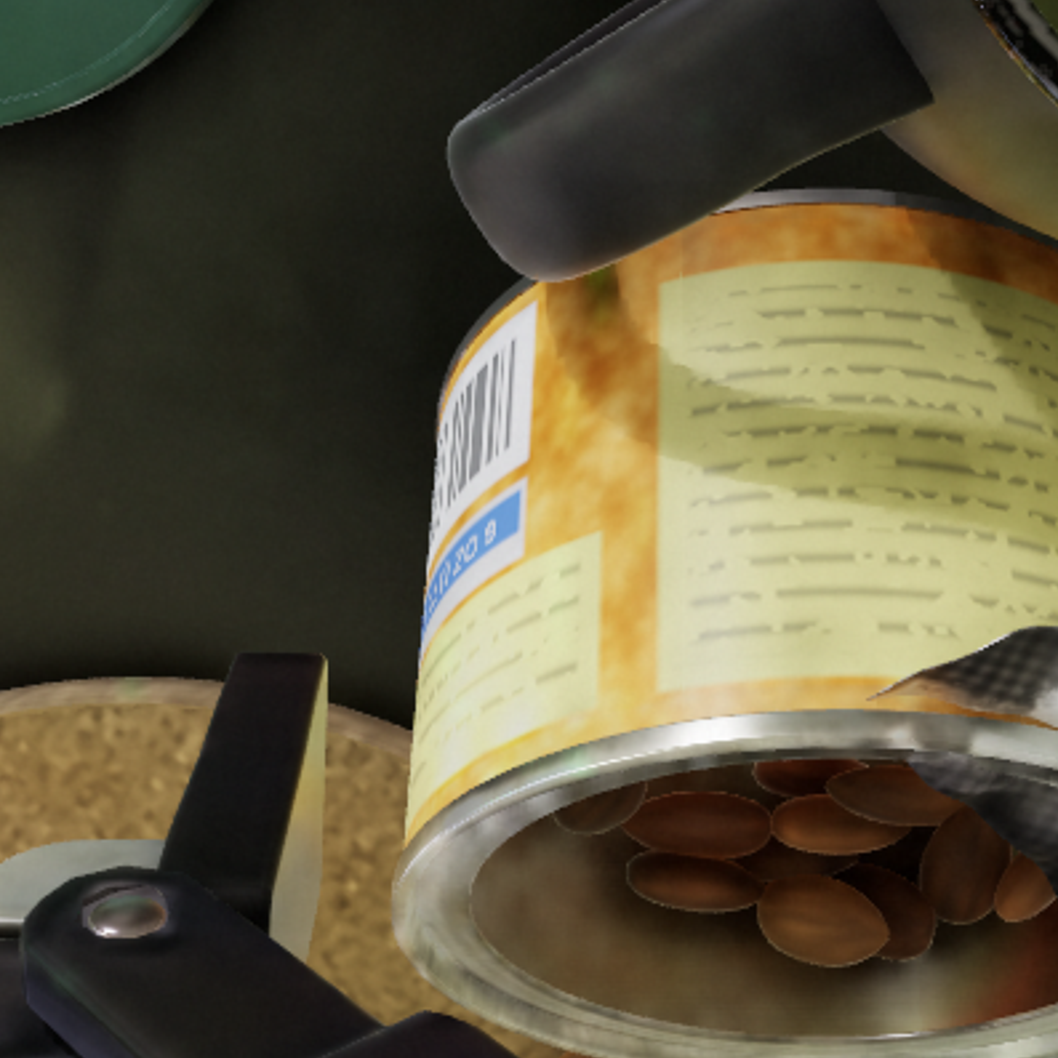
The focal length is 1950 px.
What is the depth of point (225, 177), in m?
0.247
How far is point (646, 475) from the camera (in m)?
0.177
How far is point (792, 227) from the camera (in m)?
0.188
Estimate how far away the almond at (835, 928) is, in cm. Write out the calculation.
True size ~ 1.5 cm
Edge pixels: (763, 892), (879, 950)
Size in pixels = sqrt((879 - 763)**2 + (950 - 892)**2) = 130 px
Distance = focal length * true size / size in pixels = 1950 * 1.5 / 130 = 22.5 cm
